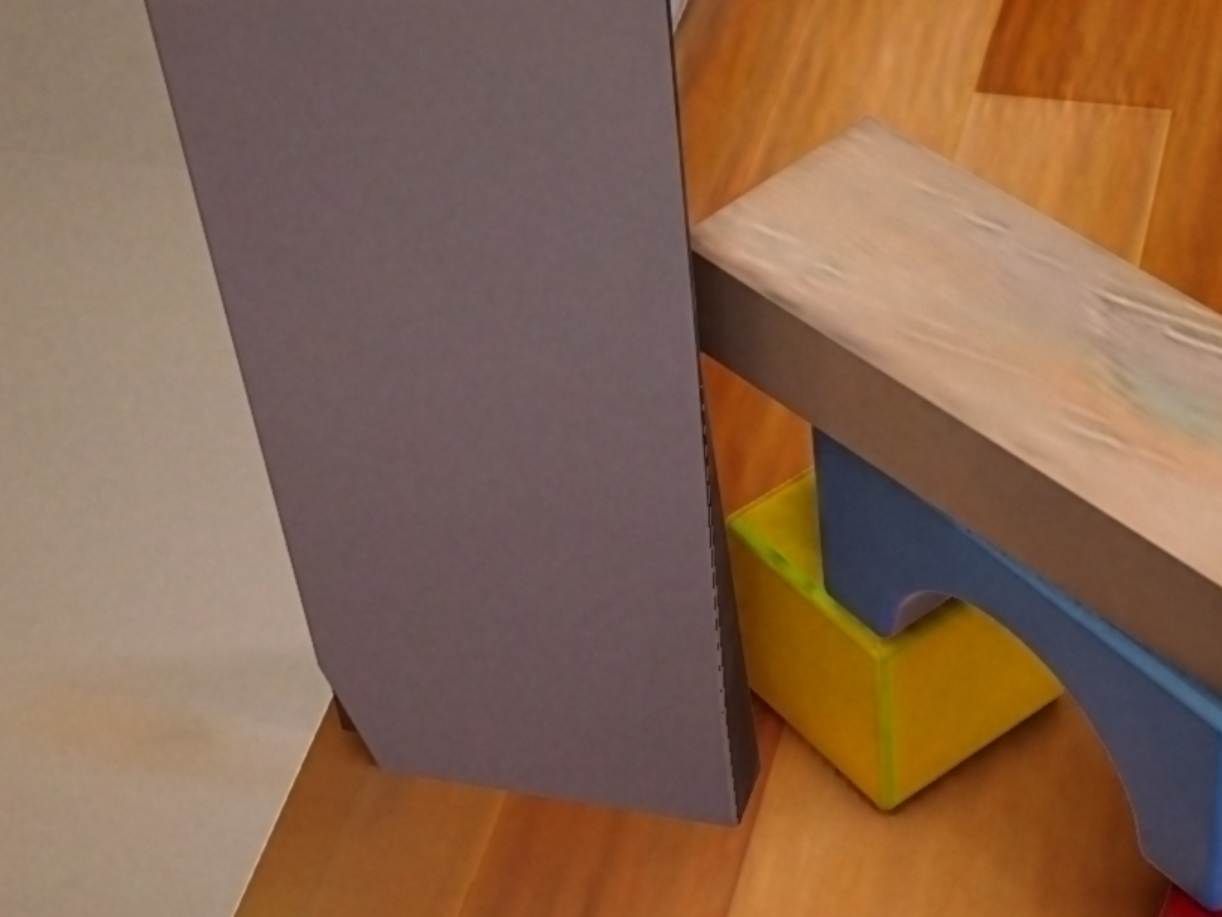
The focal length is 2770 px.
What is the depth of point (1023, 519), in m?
0.267
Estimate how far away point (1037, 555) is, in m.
0.269
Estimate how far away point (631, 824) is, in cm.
32.8
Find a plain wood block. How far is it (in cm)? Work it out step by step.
Location: (998, 375)
Edges: (1019, 562), (1194, 299)
Size in the image = sqrt((1194 - 1019)**2 + (562 - 299)**2) = 316 px
Real size ~ 3.2 cm
Distance = focal length * real size / size in the image = 2770 * 3.2 / 316 = 28.1 cm
